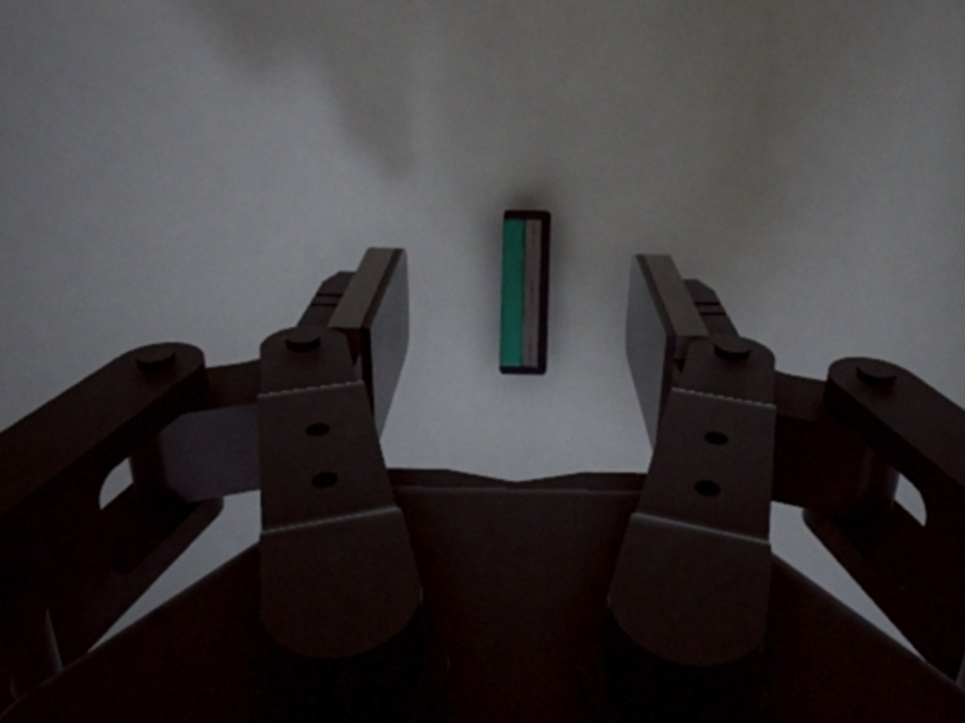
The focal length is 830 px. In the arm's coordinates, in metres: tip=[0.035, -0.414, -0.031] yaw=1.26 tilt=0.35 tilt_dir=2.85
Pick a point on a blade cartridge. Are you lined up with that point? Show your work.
Blade cartridge: pixel (520, 294)
Going straight down, the gripper lands at: (518, 294)
Offset right in the picture ≈ 0.000 m
Offset up in the picture ≈ -0.001 m
Picture right, in the arm's axes = (cos(yaw), sin(yaw)) = (cos(1.26), sin(1.26)) = (0.306, 0.952)
Picture up, in the arm's axes = (-sin(yaw), cos(yaw)) = (-0.952, 0.306)
Move = offset right × picture right + offset up × picture up = 0.000 × (0.306, 0.952) + (-0.001) × (-0.952, 0.306) = (0.001, 0.000) m
Target = tip + move = (0.035, -0.414) + (0.001, 0.000) = (0.036, -0.414) m
Length of the move = √(0.001² + 0.000²) = 0.001 m
Lined up (within 0.02 m)? 0.001 < 0.02, so yes
